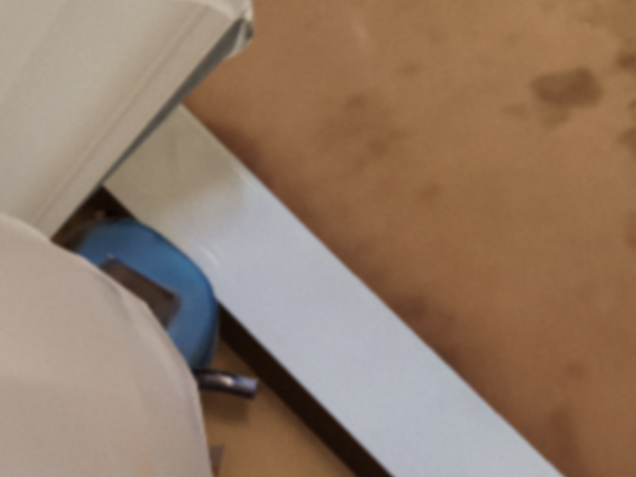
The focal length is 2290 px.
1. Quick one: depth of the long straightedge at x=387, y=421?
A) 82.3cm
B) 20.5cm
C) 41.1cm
A)
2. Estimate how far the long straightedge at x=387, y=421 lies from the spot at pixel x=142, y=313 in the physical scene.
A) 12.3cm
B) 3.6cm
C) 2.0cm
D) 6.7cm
A)
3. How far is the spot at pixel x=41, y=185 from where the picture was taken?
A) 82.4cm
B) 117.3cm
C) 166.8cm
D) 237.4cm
A)
